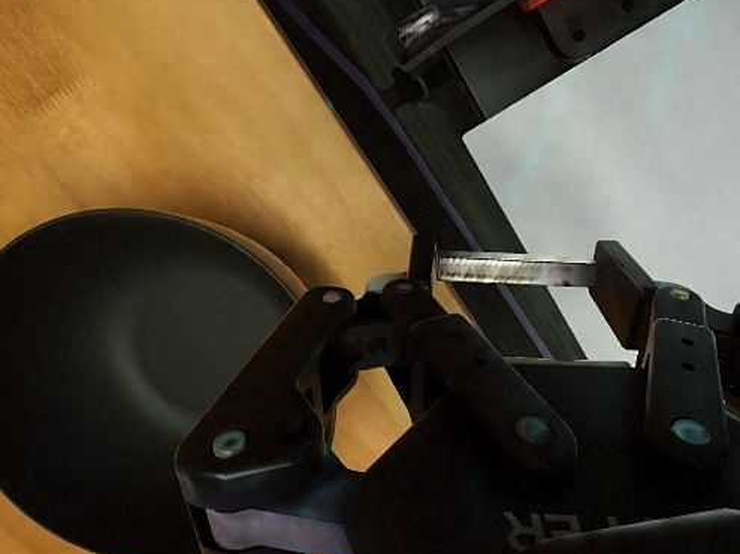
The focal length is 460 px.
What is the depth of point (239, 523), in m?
0.074
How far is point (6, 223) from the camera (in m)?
0.254
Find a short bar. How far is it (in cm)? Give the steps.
Position in the image: (586, 278)
Edge pixels: (436, 265), (596, 272)
Apparent size = sqrt((596 - 436)^2 + (272 - 265)^2) = 160 px
Actual size ≈ 5.6 cm
Depth = focal length * actual size / apparent size = 460 * 5.6 / 160 = 16.1 cm
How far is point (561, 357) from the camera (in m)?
1.047
